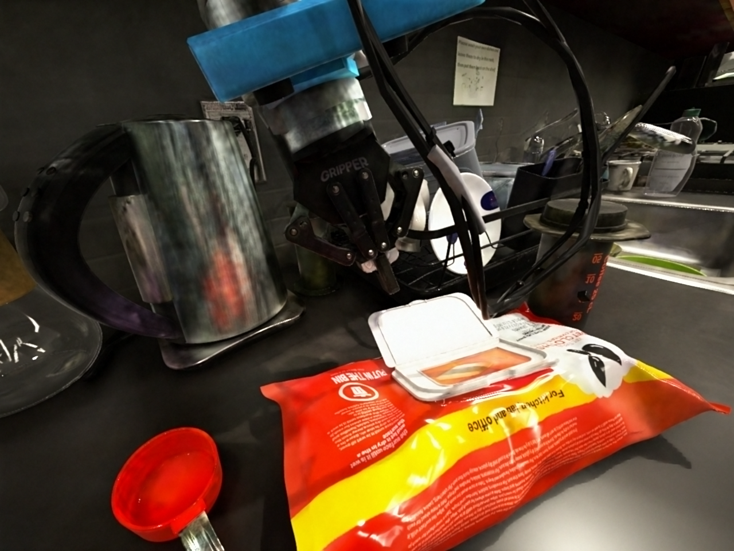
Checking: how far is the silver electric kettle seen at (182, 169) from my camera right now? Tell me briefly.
25.2 cm.
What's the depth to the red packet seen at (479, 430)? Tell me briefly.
The camera is 16.5 cm from the red packet seen at (479, 430).
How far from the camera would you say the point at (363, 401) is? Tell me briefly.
Close to 19.1 cm.
